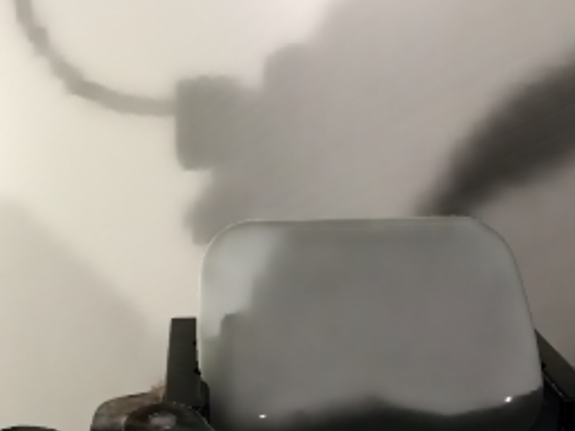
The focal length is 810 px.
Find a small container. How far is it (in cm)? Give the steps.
Location: (289, 317)
Endpoints: (200, 373), (540, 367)
Apparent span = √((540 - 200)² + (373 - 367)²) = 340 px
Real span ≈ 5.5 cm
Distance = focal length × real span / apparent span = 810 × 5.5 / 340 = 13.1 cm
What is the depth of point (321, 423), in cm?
12.7
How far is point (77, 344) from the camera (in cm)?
32.6
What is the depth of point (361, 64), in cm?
32.6
